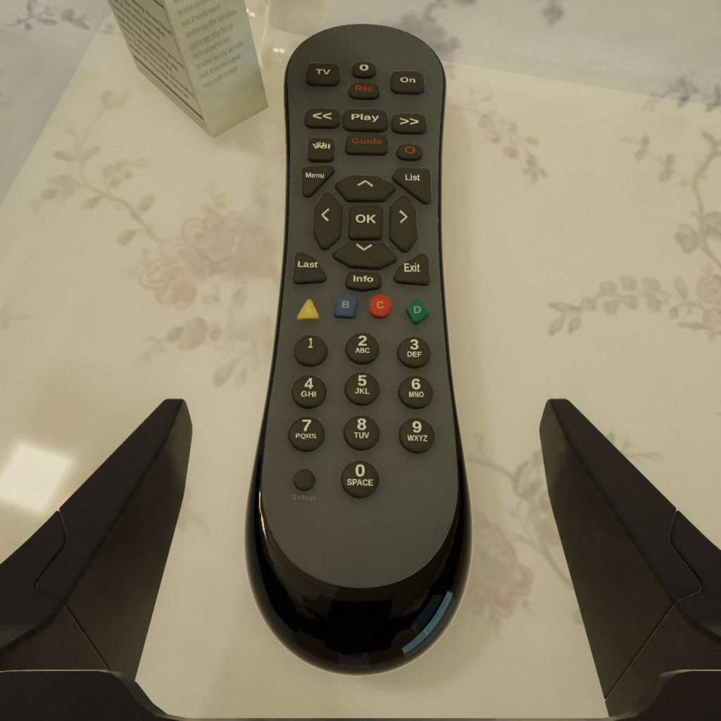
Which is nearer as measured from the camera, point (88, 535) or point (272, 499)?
point (88, 535)

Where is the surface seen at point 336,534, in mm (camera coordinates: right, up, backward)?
(-5, -38, -134)

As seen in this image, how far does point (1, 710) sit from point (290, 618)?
0.12 m

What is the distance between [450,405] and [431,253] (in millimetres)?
44

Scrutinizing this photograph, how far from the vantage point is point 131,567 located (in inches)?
4.25

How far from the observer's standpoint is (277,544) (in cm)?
13.3

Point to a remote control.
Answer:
(372, 275)

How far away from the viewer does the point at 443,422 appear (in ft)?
0.48

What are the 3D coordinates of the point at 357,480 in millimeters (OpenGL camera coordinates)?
(-1, -27, -138)

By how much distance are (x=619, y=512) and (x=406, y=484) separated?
49 millimetres

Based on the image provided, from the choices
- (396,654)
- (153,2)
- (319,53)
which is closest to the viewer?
(396,654)

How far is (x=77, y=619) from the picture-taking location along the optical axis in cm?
9.1

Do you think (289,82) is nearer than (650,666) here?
No

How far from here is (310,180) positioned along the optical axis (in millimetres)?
175

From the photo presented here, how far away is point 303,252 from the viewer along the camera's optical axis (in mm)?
165

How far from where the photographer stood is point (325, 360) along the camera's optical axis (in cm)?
15.2

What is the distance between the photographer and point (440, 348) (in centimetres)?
15.4

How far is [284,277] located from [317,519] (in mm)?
64
